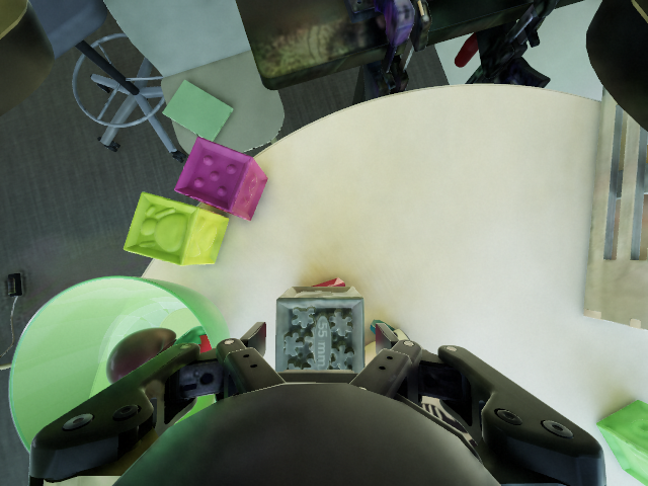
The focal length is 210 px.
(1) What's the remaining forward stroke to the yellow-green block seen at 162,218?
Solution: 2.4 cm
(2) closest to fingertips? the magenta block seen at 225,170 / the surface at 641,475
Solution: The magenta block seen at 225,170
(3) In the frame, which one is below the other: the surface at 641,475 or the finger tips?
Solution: The surface at 641,475
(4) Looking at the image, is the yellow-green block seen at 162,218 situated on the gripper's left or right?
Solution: Left
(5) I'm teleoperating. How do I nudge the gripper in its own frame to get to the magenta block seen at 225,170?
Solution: Left 8.9 cm, up 13.7 cm, forward 2.6 cm
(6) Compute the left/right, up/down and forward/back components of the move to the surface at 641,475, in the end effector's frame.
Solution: Right 32.1 cm, down 16.2 cm, forward 6.2 cm
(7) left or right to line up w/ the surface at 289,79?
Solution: Left
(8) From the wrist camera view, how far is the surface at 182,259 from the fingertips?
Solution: 13.6 cm
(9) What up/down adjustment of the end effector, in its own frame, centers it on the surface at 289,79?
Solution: Up 30.1 cm
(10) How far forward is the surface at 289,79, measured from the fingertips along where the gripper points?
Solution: 11.5 cm
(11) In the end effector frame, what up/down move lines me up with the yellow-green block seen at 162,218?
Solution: Up 9.2 cm
